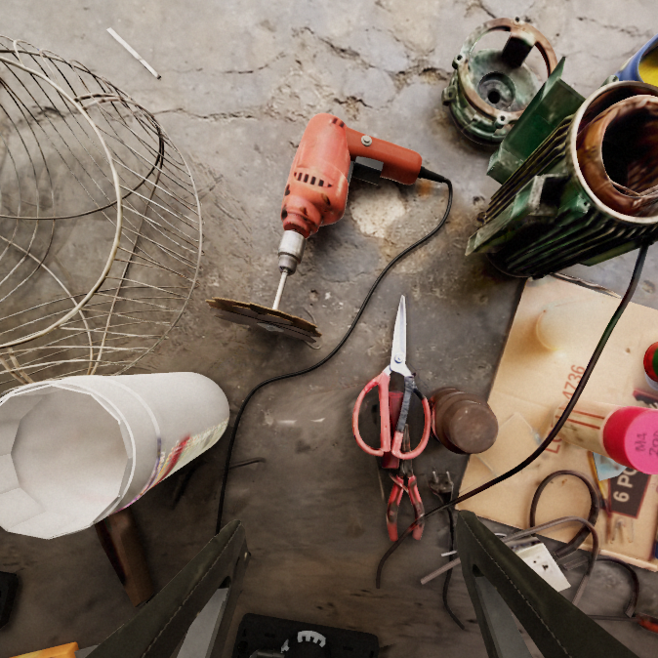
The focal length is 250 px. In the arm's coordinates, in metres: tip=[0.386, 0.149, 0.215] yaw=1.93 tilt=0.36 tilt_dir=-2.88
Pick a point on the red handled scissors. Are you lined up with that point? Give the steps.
Red handled scissors: pixel (386, 431)
Spot straight below the gripper: (344, 402)
Error right in the picture ≈ 0.053 m
Error up in the picture ≈ -0.034 m
Picture right, in the arm's axes = (cos(yaw), sin(yaw)) = (cos(1.93), sin(1.93)) = (-0.352, 0.936)
Picture up, in the arm's axes = (-sin(yaw), cos(yaw)) = (-0.936, -0.352)
Move = error right × picture right + error up × picture up = 0.053 × (-0.352, 0.936) + (-0.034) × (-0.936, -0.352) = (0.013, 0.062) m
Goal = tip + move = (0.386, 0.149) + (0.013, 0.062) = (0.399, 0.211) m
Length of the move = √(0.013² + 0.062²) = 0.063 m
Lined up (within 0.02 m)? 0.063 ≥ 0.02, so no
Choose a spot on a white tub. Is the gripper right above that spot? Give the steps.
White tub: pixel (93, 451)
Spot straight below the gripper: (344, 402)
Error right in the picture ≈ -0.280 m
Error up in the picture ≈ -0.033 m
Picture right, in the arm's axes = (cos(yaw), sin(yaw)) = (cos(1.93), sin(1.93)) = (-0.352, 0.936)
Picture up, in the arm's axes = (-sin(yaw), cos(yaw)) = (-0.936, -0.352)
Move = error right × picture right + error up × picture up = -0.280 × (-0.352, 0.936) + (-0.033) × (-0.936, -0.352) = (0.129, -0.250) m
Goal = tip + move = (0.386, 0.149) + (0.129, -0.250) = (0.515, -0.101) m
Length of the move = √(0.129² + (-0.250)²) = 0.281 m
Lined up (within 0.02 m)? 0.281 ≥ 0.02, so no
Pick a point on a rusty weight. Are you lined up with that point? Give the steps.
Rusty weight: pixel (466, 427)
Spot straight below the gripper: (344, 402)
Error right in the picture ≈ 0.150 m
Error up in the picture ≈ -0.025 m
Picture right, in the arm's axes = (cos(yaw), sin(yaw)) = (cos(1.93), sin(1.93)) = (-0.352, 0.936)
Picture up, in the arm's axes = (-sin(yaw), cos(yaw)) = (-0.936, -0.352)
Move = error right × picture right + error up × picture up = 0.150 × (-0.352, 0.936) + (-0.025) × (-0.936, -0.352) = (-0.029, 0.149) m
Goal = tip + move = (0.386, 0.149) + (-0.029, 0.149) = (0.357, 0.298) m
Length of the move = √((-0.029)² + 0.149²) = 0.152 m
Lined up (within 0.02 m)? 0.152 ≥ 0.02, so no
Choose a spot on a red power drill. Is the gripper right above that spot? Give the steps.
Red power drill: pixel (320, 159)
Spot straight below the gripper: (344, 402)
Error right in the picture ≈ -0.020 m
Error up in the picture ≈ 0.311 m
Picture right, in the arm's axes = (cos(yaw), sin(yaw)) = (cos(1.93), sin(1.93)) = (-0.352, 0.936)
Picture up, in the arm's axes = (-sin(yaw), cos(yaw)) = (-0.936, -0.352)
Move = error right × picture right + error up × picture up = -0.020 × (-0.352, 0.936) + 0.311 × (-0.936, -0.352) = (-0.284, -0.128) m
Goal = tip + move = (0.386, 0.149) + (-0.284, -0.128) = (0.102, 0.021) m
Length of the move = √((-0.284)² + (-0.128)²) = 0.312 m
Lined up (within 0.02 m)? 0.312 ≥ 0.02, so no
